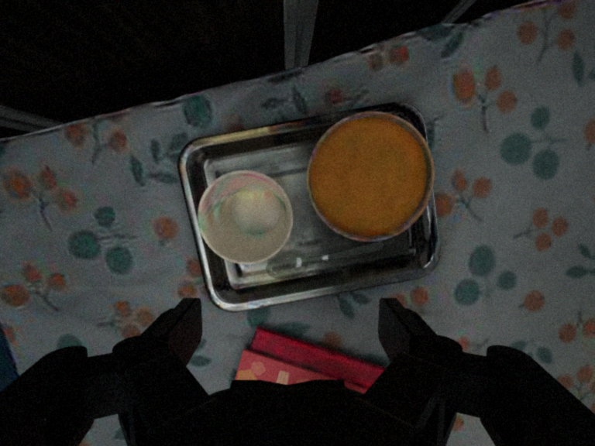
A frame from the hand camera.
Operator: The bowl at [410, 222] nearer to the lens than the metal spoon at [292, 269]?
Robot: yes
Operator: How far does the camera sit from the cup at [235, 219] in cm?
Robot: 31.9cm
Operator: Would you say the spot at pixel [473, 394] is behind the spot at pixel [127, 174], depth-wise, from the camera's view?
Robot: no
